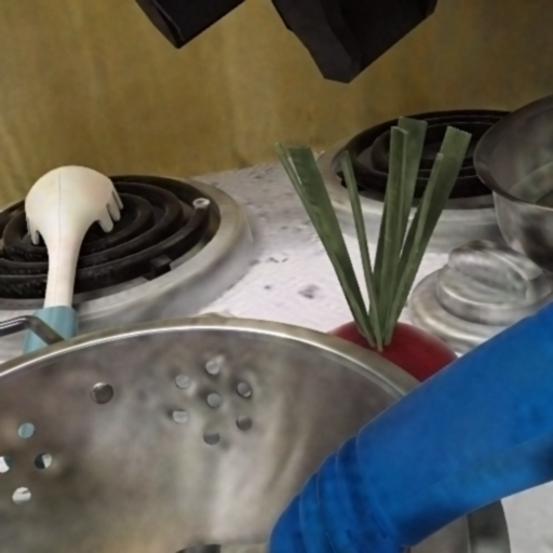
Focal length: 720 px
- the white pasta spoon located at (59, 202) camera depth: 26.0 centimeters
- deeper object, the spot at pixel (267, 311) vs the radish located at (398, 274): the spot at pixel (267, 311)
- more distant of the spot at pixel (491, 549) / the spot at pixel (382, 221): the spot at pixel (382, 221)
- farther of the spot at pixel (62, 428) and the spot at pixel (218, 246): the spot at pixel (218, 246)
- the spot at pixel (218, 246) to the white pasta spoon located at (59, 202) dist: 5.9 centimeters
